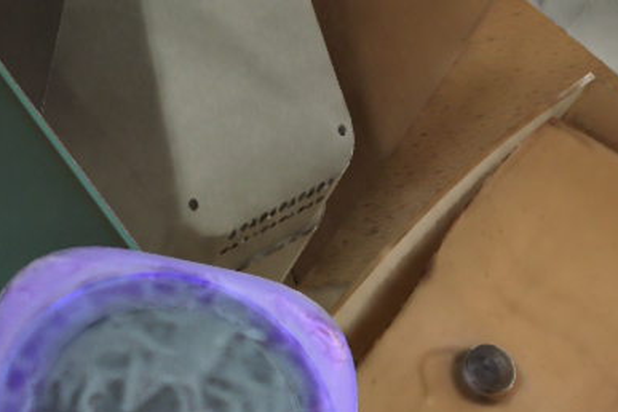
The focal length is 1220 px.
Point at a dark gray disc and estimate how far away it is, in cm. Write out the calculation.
Location: (495, 369)
Opposite edges: (469, 352), (506, 389)
Size in the image = √((506 − 469)² + (389 − 352)²) = 52 px
Actual size ≈ 4.4 cm
Distance from the camera = focal length × actual size ÷ size in the image = 1220 × 4.4 ÷ 52 = 103.2 cm
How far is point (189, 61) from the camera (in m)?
1.068
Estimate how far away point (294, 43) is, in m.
1.136
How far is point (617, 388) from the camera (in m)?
1.131
